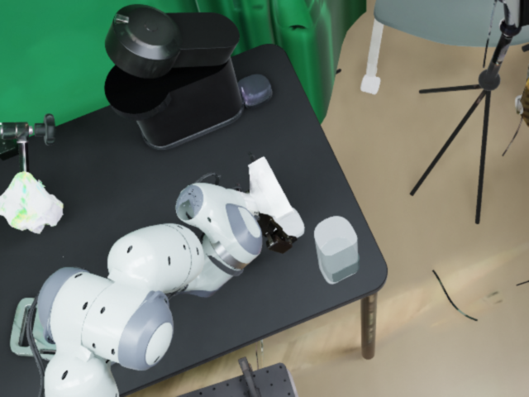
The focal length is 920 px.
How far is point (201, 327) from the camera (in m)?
2.035
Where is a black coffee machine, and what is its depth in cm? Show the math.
Position in the image: (195, 96)
Edges: (110, 105), (238, 29)
Apparent size = sqrt((238 - 110)**2 + (105 - 29)**2) = 149 px
Physical size ~ 32.4 cm
Depth = focal length * physical size / apparent size = 920 * 32.4 / 149 = 200.1 cm
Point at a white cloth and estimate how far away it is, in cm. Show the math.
Position in the image: (30, 205)
Edges: (6, 189), (56, 225)
Apparent size = sqrt((56 - 6)**2 + (225 - 189)**2) = 62 px
Physical size ~ 13.2 cm
Depth = focal length * physical size / apparent size = 920 * 13.2 / 62 = 195.9 cm
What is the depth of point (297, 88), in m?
2.243
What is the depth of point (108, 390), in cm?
138.5
